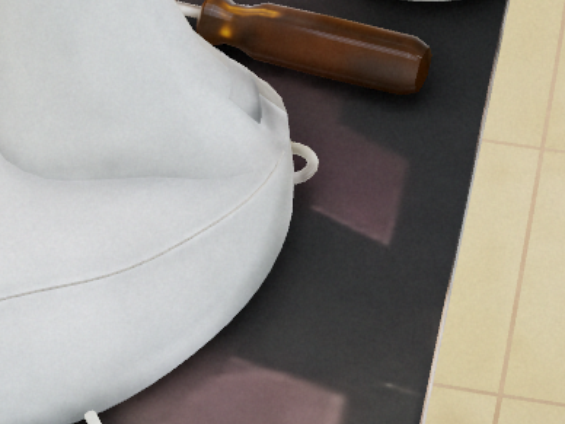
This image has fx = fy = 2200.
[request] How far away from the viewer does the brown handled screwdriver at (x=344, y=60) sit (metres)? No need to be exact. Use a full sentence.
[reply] The brown handled screwdriver at (x=344, y=60) appears at a camera distance of 0.89 m.
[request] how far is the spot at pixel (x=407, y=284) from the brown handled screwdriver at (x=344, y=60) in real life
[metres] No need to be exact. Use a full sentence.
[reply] The Euclidean distance from the brown handled screwdriver at (x=344, y=60) to the spot at pixel (x=407, y=284) measures 0.11 m.
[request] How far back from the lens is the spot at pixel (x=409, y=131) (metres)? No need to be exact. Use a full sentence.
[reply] Relative to the camera, the spot at pixel (x=409, y=131) sits at a depth of 0.88 m.
